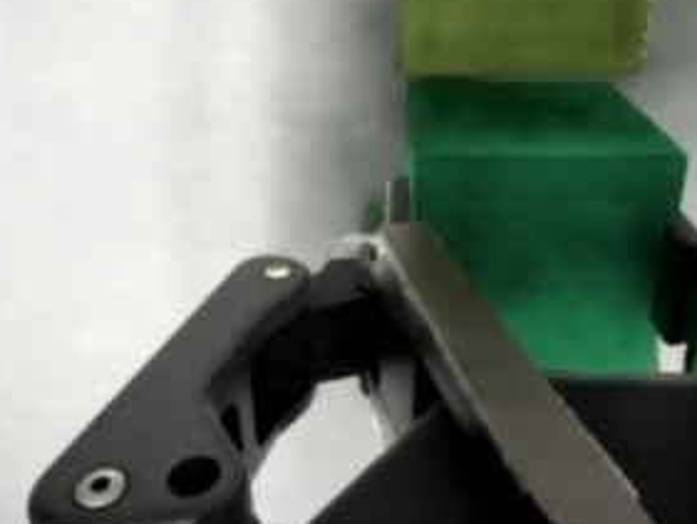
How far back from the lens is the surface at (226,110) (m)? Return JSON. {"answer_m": 0.214}
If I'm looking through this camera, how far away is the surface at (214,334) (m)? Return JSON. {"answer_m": 0.106}
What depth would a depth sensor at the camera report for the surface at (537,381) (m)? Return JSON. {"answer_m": 0.080}
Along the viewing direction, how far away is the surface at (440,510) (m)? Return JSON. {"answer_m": 0.080}
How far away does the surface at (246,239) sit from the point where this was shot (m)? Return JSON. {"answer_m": 0.237}
